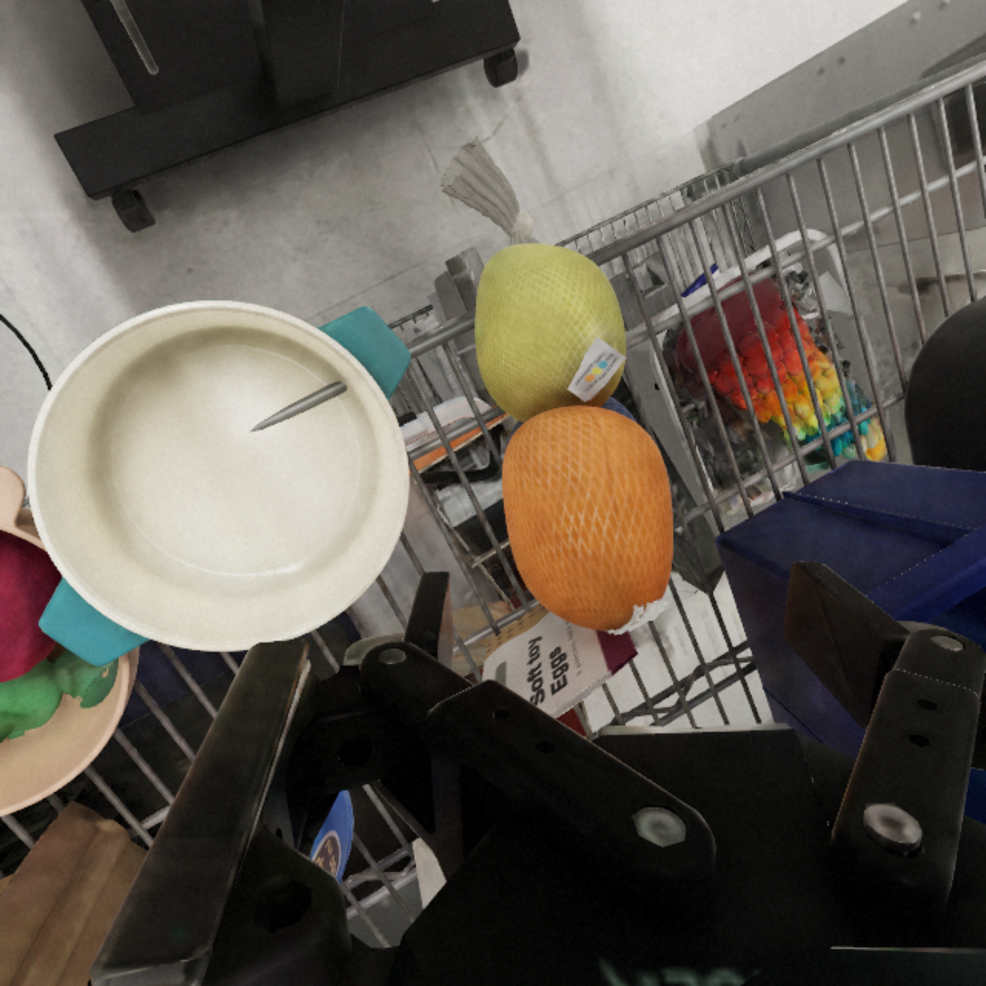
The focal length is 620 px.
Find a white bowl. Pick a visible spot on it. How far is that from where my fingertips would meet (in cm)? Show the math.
Where the fingertips would meet: pixel (608, 581), depth: about 17.0 cm
White bowl: pixel (150, 533), depth: about 26.5 cm
Ahead = object depth - fingertip depth = 26.5 - 17.0 = 9.5 cm
Right of the fingertips: about -17.7 cm
Down from the fingertips: about -0.7 cm
Straight-line distance = sqrt(ahead^2 + right^2 + down^2) = sqrt(9.5^2 + (-17.7)^2 + (-0.7)^2) = 20.1 cm
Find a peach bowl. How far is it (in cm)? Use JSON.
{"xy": [51, 751], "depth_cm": 25.5}
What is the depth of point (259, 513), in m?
0.278
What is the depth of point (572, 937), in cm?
6.4
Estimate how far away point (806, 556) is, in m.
0.287
